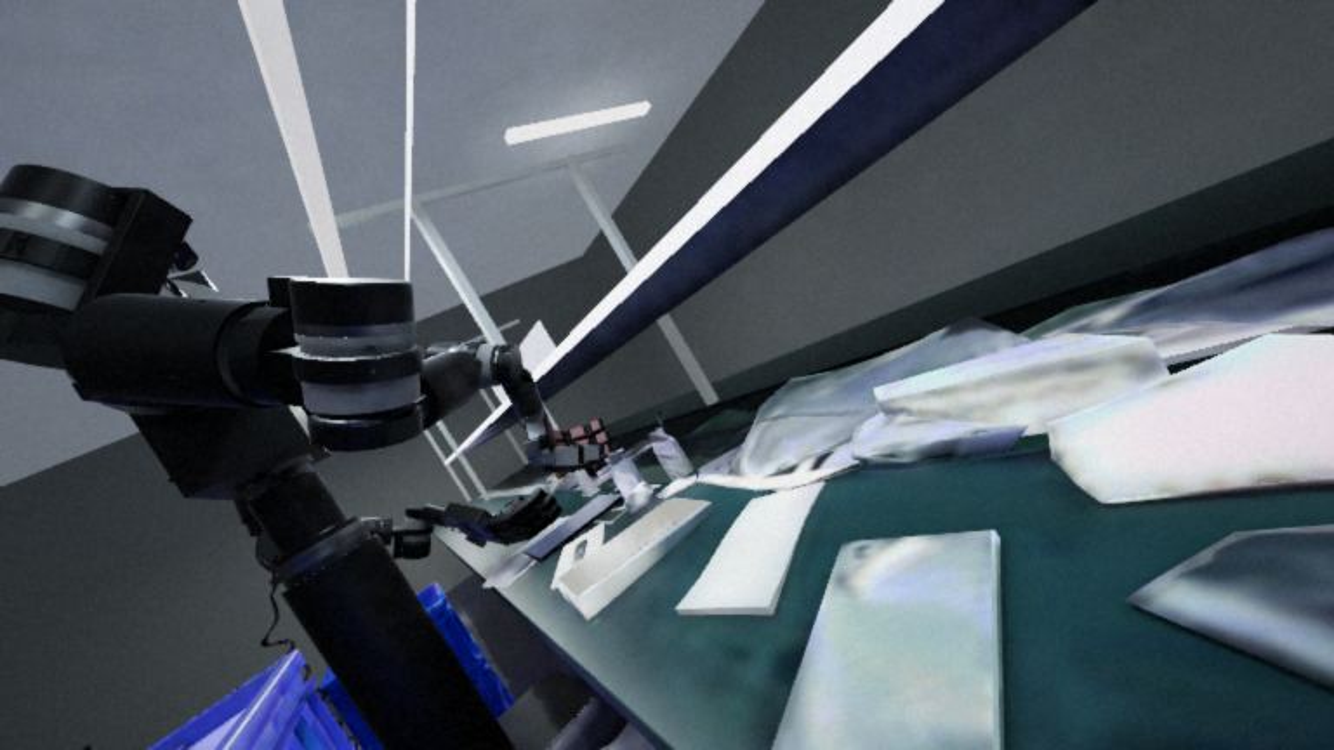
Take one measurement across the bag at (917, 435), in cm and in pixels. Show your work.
Physical size: about 20.1 cm
Edge pixels: (851, 440), (1027, 427)
Apparent size = sqrt((1027 - 851)^2 + (440 - 427)^2) = 176 px
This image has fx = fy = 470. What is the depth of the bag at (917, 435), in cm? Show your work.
Depth = focal length * physical size / apparent size = 470 * 20.1 / 176 = 53.7 cm
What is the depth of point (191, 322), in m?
0.419
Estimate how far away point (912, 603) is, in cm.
34.0
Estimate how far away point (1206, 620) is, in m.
0.230
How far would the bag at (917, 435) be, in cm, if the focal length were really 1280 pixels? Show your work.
Depth = focal length * physical size / apparent size = 1280 * 20.1 / 176 = 146.2 cm
